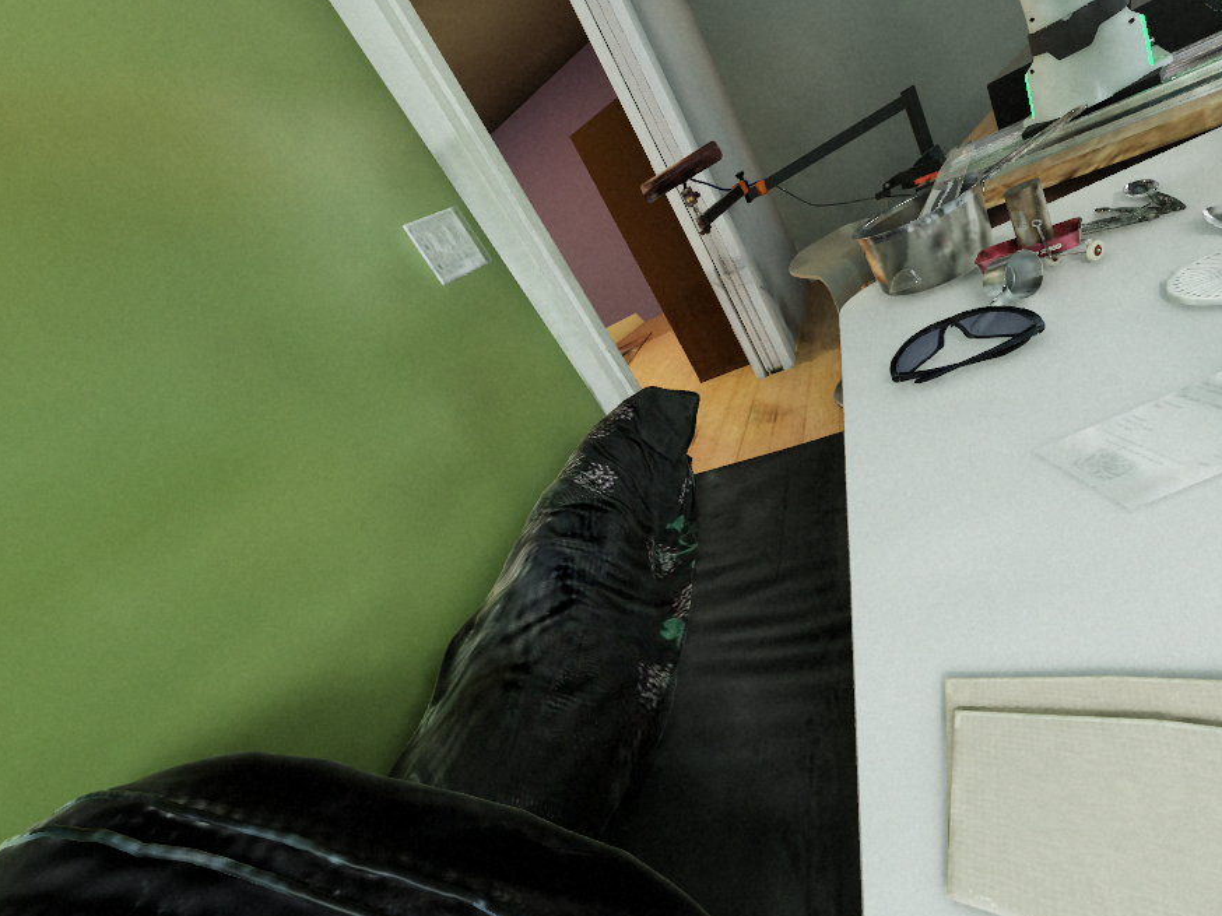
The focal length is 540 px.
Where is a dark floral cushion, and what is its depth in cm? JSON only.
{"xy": [607, 655], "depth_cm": 67.0}
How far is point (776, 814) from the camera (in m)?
0.502
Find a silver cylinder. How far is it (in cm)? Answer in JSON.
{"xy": [1025, 206], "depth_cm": 59.5}
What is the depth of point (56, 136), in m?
0.604
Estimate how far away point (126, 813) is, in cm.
34.0
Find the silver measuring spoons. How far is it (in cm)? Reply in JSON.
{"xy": [1169, 204], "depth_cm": 59.2}
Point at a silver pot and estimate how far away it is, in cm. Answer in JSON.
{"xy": [898, 235], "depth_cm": 74.3}
